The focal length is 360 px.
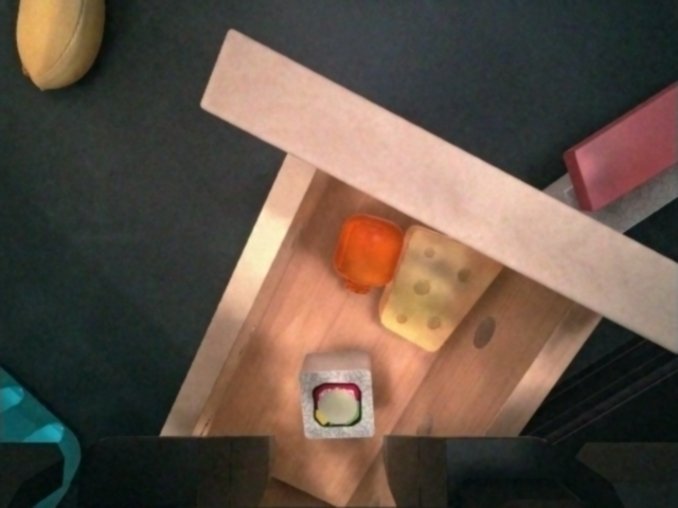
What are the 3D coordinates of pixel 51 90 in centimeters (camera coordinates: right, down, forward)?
(-15.5, -8.8, 19.3)

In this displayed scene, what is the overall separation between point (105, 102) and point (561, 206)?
22.4cm

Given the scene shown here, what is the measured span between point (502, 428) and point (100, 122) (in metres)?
0.240

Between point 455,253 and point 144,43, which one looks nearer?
point 455,253

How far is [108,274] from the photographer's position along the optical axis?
212mm

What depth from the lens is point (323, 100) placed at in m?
0.052

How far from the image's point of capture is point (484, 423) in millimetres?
130

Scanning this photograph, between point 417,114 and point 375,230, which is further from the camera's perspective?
point 417,114

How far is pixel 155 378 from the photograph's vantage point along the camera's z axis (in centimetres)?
22.3

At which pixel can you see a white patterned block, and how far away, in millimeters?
(343, 377), 177 millimeters

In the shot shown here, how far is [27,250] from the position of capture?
0.695 ft

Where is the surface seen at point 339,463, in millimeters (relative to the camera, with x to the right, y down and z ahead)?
(0, 123, 211)

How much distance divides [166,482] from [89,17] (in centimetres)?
19.9

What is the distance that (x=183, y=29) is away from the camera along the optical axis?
18.4 cm

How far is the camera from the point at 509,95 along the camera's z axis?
181mm

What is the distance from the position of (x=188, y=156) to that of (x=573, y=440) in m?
0.260

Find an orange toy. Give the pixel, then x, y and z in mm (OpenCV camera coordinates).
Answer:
(375, 250), at (16, -2, 156)

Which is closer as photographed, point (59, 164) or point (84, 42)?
point (84, 42)

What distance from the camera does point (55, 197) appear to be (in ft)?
0.671
